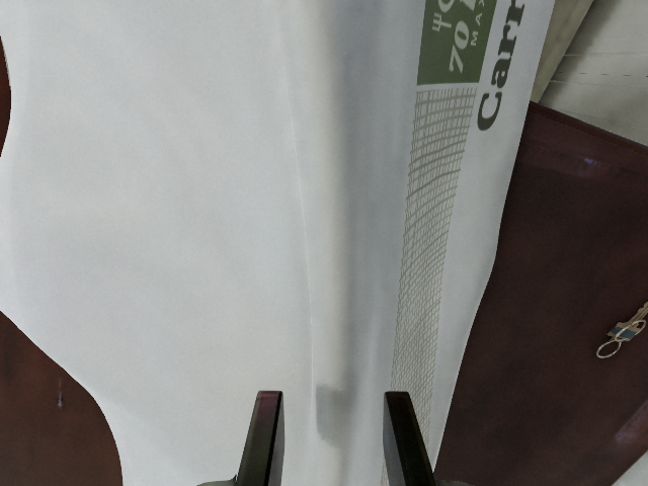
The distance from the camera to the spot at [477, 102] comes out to 19.2 cm.
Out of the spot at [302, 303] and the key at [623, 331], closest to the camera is the spot at [302, 303].
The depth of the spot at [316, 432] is 13.1 cm.
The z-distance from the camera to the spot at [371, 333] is 13.1 cm.
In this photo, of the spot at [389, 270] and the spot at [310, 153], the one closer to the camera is the spot at [310, 153].
